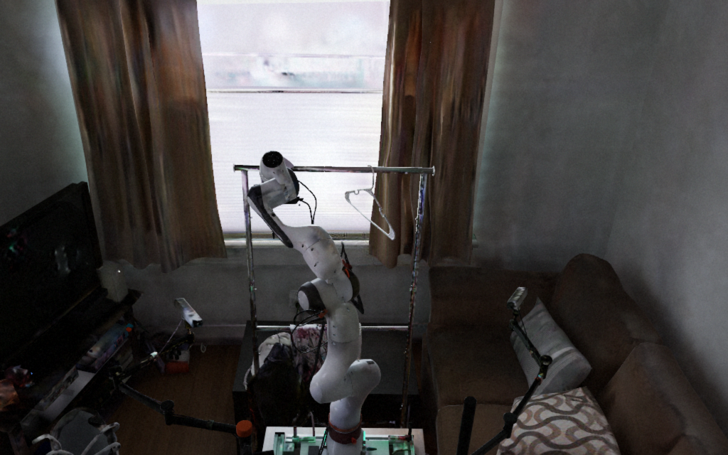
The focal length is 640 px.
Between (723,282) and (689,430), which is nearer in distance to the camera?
(689,430)

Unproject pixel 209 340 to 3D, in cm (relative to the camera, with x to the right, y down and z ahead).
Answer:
(-97.0, 71.2, 403.4)

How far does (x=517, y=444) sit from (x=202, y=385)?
1.899m

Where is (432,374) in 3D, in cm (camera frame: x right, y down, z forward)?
(35.7, 76.3, 334.3)

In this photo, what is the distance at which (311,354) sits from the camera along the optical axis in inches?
114.27

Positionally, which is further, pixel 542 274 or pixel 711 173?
pixel 542 274

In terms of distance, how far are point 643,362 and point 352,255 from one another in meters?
1.649

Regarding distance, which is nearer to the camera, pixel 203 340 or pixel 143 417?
pixel 143 417

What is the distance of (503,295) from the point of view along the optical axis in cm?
349.5

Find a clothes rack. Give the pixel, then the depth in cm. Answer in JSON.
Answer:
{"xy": [428, 170], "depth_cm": 250.3}

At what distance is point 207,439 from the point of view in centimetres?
338.7

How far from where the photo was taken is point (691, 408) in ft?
8.285

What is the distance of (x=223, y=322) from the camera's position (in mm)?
4005

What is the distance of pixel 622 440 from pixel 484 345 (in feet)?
2.901

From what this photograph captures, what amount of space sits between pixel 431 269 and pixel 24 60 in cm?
233.5

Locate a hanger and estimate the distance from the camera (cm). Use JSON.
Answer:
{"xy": [348, 193], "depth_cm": 272.7}

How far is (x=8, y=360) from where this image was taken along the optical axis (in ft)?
9.589

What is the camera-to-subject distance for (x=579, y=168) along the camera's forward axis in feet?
11.941

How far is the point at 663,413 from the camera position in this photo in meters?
2.532
